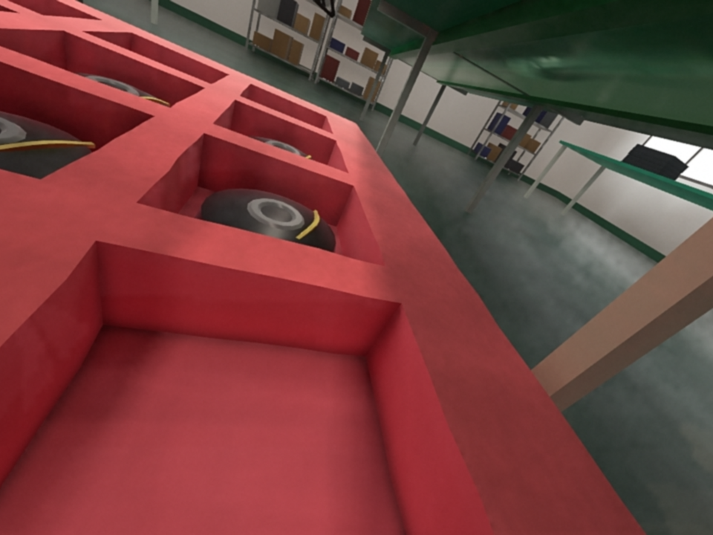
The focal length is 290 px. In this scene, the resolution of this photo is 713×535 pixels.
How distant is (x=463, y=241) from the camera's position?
1.428m

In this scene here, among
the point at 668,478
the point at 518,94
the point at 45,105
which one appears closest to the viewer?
the point at 45,105

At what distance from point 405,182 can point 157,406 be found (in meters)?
1.964

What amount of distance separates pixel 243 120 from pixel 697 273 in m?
0.188

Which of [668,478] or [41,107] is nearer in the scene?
[41,107]

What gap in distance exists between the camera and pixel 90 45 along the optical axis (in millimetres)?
131

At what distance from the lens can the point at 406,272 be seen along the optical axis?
80 millimetres

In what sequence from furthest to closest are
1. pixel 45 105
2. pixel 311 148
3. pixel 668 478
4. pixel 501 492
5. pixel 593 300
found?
pixel 593 300 > pixel 668 478 > pixel 311 148 > pixel 45 105 > pixel 501 492

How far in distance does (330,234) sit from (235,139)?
0.164ft

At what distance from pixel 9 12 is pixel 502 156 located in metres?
1.990

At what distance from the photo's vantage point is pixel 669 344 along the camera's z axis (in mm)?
1455

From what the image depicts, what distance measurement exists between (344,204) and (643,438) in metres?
1.079

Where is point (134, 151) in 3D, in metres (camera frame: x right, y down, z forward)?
(-0.054, -0.028, 0.072)

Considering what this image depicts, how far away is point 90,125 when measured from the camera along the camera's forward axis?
3.66 inches

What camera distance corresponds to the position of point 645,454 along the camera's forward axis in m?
0.705

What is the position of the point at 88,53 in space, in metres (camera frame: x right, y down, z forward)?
(-0.121, -0.096, 0.133)

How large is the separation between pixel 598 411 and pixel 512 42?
41.04 inches

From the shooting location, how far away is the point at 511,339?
2.885 feet

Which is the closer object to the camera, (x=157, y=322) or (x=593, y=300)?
(x=157, y=322)

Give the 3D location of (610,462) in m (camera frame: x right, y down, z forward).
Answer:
(0.551, 0.423, 0.636)

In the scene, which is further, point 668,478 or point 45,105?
point 668,478

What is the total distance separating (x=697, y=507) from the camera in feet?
2.081

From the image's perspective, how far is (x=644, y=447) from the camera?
28.53 inches
